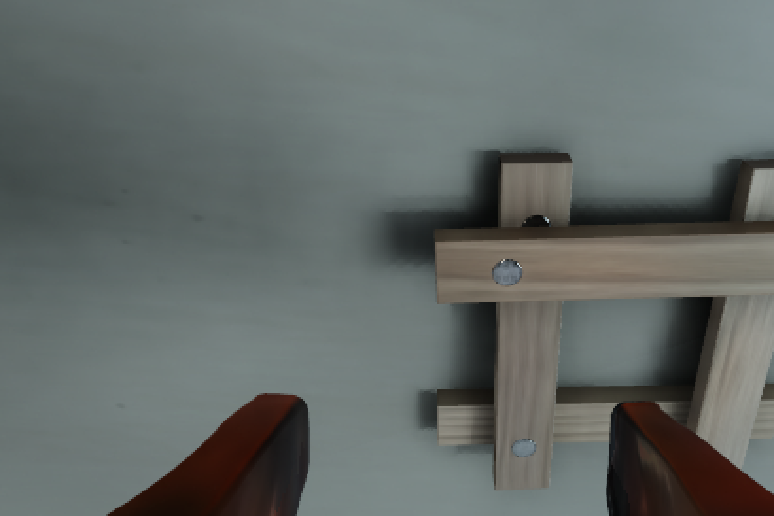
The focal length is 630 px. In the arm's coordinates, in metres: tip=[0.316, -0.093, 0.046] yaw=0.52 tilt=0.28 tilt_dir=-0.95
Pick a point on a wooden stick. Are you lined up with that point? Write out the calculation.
Wooden stick: at (519, 403)
Spot straight below the gripper: (442, 285)
Offset right in the image ≈ 0.021 m
Offset up in the image ≈ -0.046 m
Image right, in the arm's axes = (cos(yaw), sin(yaw)) = (cos(0.52), sin(0.52)) = (0.868, 0.497)
Image up, in the arm's axes = (-sin(yaw), cos(yaw)) = (-0.497, 0.868)
Move = offset right · image right + offset up · image up = 0.021 · (0.868, 0.497) + (-0.046) · (-0.497, 0.868) = (0.041, -0.029) m
Target = tip + move = (0.316, -0.093) + (0.041, -0.029) = (0.357, -0.122) m
Distance to move = √(0.041² + (-0.029)²) = 0.050 m
Lined up (within 0.02 m)? 0.050 ≥ 0.02, so no
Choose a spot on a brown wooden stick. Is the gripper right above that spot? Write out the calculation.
Brown wooden stick: at (667, 252)
Spot straight below the gripper: (442, 285)
Offset right in the image ≈ 0.055 m
Offset up in the image ≈ 0.008 m
Image right, in the arm's axes = (cos(yaw), sin(yaw)) = (cos(0.52), sin(0.52)) = (0.868, 0.497)
Image up, in the arm's axes = (-sin(yaw), cos(yaw)) = (-0.497, 0.868)
Move = offset right · image right + offset up · image up = 0.055 · (0.868, 0.497) + 0.008 · (-0.497, 0.868) = (0.044, 0.034) m
Target = tip + move = (0.316, -0.093) + (0.044, 0.034) = (0.360, -0.059) m
Distance to move = √(0.044² + 0.034²) = 0.056 m
Lined up (within 0.02 m)? 0.056 ≥ 0.02, so no
